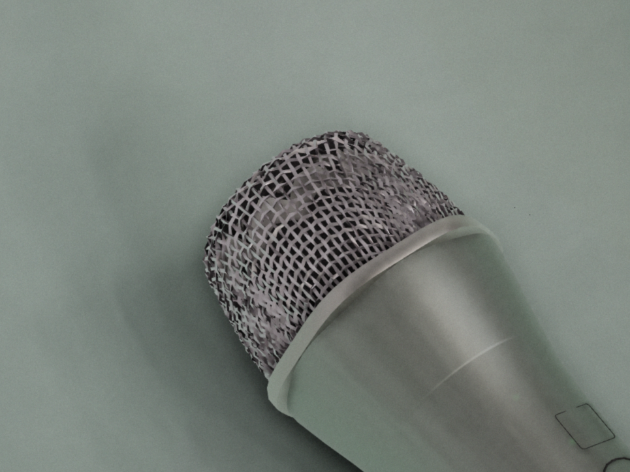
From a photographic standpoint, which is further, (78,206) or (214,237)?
(78,206)

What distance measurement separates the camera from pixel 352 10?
22.17 inches

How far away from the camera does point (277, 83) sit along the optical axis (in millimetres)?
552

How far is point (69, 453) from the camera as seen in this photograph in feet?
1.647

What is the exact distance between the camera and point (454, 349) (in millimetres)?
465

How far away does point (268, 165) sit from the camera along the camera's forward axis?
489 mm

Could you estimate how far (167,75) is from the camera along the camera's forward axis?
0.553 m

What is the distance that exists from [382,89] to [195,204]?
4.8 centimetres

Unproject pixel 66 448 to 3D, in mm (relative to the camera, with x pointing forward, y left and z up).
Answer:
(503, 47, -40)

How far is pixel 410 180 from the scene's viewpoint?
48.6cm

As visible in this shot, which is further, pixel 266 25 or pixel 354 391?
pixel 266 25

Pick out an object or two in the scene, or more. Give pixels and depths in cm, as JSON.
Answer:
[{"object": "silver microphone", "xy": [434, 429], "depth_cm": 46.3}]

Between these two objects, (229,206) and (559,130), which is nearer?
(229,206)

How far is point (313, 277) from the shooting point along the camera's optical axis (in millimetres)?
472

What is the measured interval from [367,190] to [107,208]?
75 millimetres

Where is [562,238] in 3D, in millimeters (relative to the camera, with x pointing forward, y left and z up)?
(531, -49, 0)

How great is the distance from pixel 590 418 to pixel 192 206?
107 millimetres

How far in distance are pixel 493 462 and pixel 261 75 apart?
126 mm
